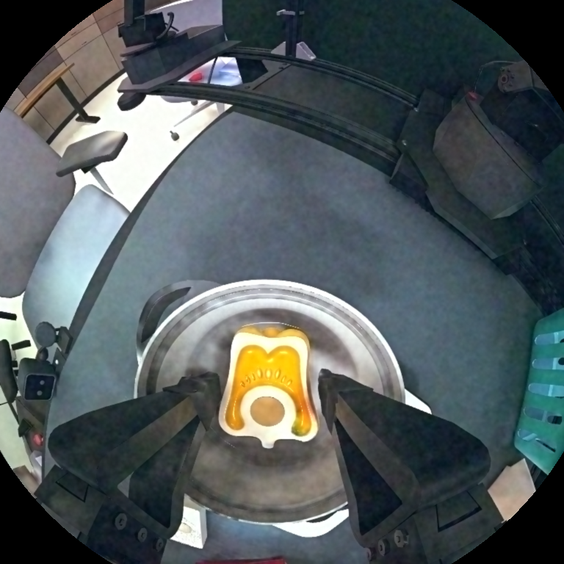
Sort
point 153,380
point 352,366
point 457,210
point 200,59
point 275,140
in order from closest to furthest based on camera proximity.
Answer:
point 153,380, point 352,366, point 457,210, point 275,140, point 200,59

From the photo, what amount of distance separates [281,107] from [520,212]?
0.333 meters

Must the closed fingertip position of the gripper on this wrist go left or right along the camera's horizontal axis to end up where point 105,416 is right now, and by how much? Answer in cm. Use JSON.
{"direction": "left", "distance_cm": 4.3}

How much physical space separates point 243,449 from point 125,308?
15.7 cm

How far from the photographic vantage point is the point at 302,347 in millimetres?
96

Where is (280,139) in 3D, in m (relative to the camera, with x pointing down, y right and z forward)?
(-0.157, -0.001, 0.216)

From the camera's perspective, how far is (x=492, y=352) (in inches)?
6.51

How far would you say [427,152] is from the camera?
176mm

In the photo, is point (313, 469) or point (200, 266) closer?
point (313, 469)

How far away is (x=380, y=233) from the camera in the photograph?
191 mm

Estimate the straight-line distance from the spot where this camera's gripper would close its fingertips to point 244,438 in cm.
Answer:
5.8

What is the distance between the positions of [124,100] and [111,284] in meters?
0.330

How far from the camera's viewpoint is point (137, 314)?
174mm

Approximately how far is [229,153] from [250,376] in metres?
0.216

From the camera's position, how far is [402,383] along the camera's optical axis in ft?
0.253

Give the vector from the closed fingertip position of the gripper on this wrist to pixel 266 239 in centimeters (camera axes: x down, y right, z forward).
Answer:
(-8.2, -0.6, 8.6)

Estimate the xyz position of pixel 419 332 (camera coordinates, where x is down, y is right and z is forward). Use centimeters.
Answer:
(4.5, 12.2, 17.2)

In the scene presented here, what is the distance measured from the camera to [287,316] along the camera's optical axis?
0.134m

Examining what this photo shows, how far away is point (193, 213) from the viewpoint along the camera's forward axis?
194 millimetres

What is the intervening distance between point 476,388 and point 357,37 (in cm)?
48.9

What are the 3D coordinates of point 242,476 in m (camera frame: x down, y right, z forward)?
(0.111, -0.023, 0.095)

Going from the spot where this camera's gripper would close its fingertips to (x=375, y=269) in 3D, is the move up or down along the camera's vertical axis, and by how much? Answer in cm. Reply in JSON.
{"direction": "up", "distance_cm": 5.7}

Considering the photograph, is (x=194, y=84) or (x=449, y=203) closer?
(x=449, y=203)

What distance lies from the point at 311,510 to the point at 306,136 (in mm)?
310

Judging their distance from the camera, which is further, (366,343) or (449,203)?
(449,203)

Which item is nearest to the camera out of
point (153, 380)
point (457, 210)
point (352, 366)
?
point (153, 380)

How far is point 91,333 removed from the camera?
0.168 m
